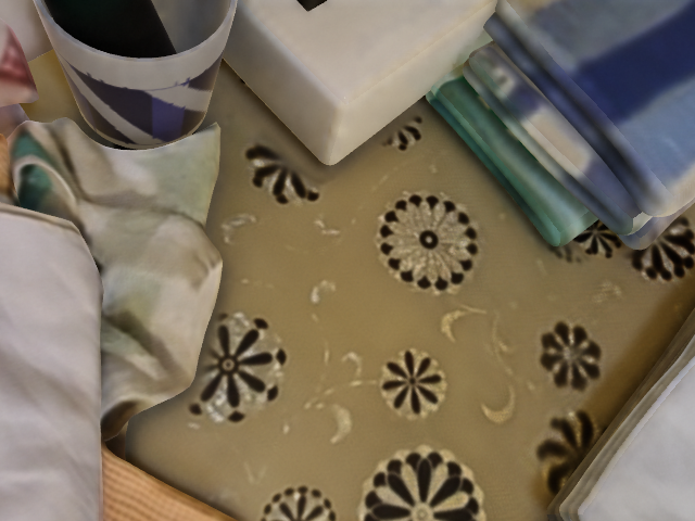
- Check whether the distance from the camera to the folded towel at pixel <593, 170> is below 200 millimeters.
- no
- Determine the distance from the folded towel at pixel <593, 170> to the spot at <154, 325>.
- 273 millimeters
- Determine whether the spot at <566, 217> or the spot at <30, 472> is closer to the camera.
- the spot at <30, 472>
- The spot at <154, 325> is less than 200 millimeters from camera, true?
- no
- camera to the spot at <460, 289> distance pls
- 421 millimeters
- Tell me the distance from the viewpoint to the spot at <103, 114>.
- 363 millimeters
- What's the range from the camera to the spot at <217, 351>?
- 370 millimeters
